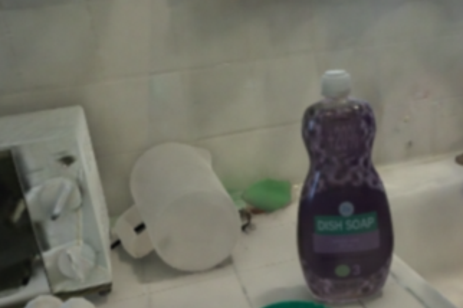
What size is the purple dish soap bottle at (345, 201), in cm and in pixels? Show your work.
Actual size ≈ 21.8 cm
Endpoints: (345, 95), (345, 302)
Size in the image = 302 - 95 = 207 px
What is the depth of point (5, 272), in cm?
56.7
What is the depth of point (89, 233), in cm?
58.2
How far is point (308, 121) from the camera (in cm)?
50.1
